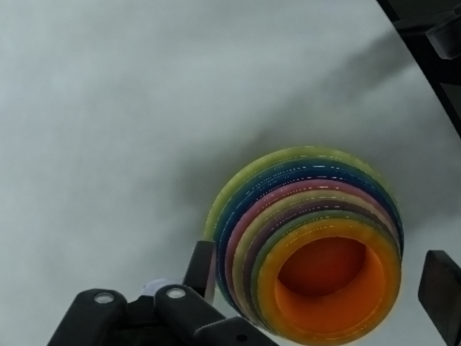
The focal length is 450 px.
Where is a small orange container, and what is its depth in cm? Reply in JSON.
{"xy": [354, 263], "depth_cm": 17.8}
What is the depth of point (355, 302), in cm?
16.7
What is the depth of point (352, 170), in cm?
16.9
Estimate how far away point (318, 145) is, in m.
0.221
